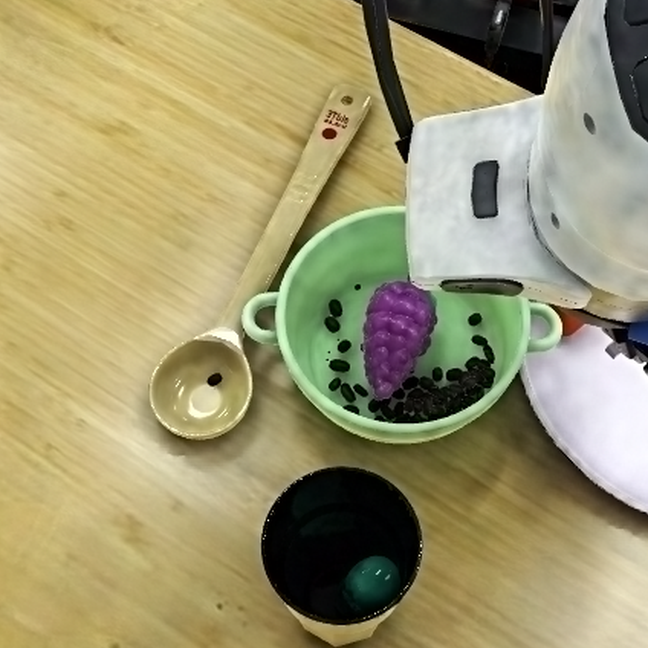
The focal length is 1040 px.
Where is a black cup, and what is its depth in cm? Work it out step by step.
Pixel: (327, 521)
Edges: (287, 606), (396, 487)
Size in the image = sqrt((396 - 287)^2 + (606 - 487)^2) = 161 px
Physical size: about 7.8 cm
Distance from the camera = focal length * physical size / size in the image = 1040 * 7.8 / 161 = 50.4 cm
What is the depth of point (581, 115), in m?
0.26
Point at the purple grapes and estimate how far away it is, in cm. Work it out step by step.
Pixel: (408, 327)
Edges: (362, 328), (428, 348)
Size in the image = sqrt((428 - 362)^2 + (348 - 328)^2) = 69 px
Physical size: about 4.3 cm
Distance from the camera = focal length * physical size / size in the image = 1040 * 4.3 / 69 = 64.8 cm
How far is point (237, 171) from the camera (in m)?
0.74
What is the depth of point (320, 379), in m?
0.67
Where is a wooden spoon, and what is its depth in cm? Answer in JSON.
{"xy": [200, 407], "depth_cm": 65.8}
